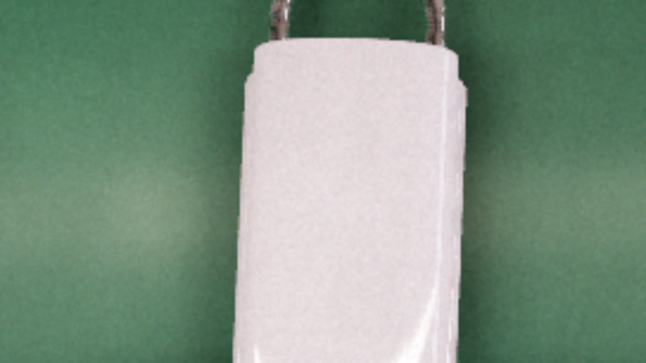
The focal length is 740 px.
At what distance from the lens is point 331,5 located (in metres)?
0.150

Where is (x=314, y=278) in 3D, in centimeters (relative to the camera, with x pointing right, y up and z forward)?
(-0.1, -1.6, 12.1)

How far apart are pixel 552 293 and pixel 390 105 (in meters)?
0.056

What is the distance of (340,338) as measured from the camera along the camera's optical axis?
11.9cm

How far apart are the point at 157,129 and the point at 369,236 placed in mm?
55

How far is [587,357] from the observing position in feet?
0.486

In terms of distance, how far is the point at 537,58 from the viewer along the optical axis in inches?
5.81

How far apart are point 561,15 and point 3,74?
112 millimetres

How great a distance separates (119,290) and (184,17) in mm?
57

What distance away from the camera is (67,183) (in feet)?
0.508

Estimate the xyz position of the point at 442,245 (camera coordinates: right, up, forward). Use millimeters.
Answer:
(20, -11, 124)

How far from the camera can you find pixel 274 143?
126mm

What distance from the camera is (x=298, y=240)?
0.402ft

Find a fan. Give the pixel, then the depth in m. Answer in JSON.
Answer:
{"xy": [343, 328], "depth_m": 0.119}

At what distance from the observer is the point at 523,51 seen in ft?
0.485
